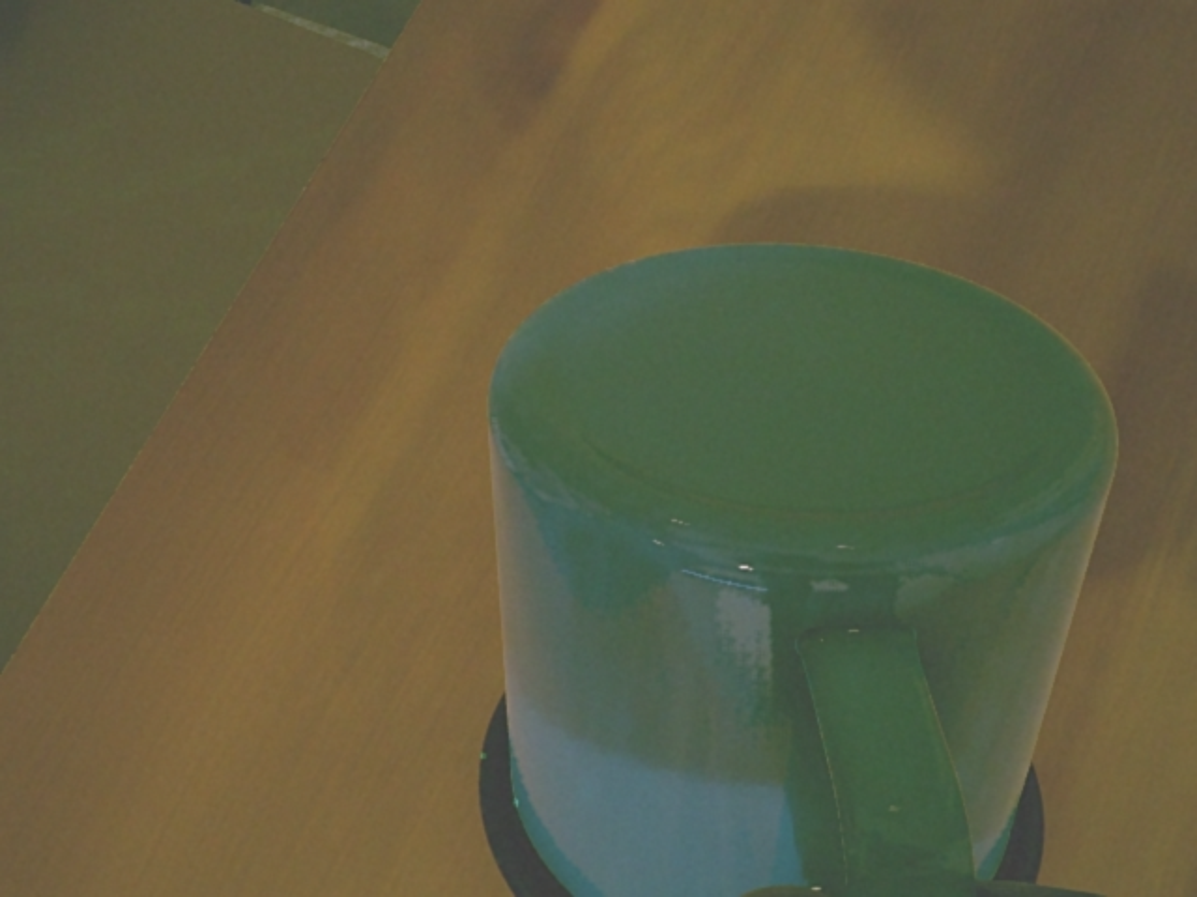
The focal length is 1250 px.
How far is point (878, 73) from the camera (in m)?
0.299
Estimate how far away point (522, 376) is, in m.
0.160
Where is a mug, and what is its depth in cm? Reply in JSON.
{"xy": [893, 458], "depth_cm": 14.6}
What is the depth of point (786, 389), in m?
0.159
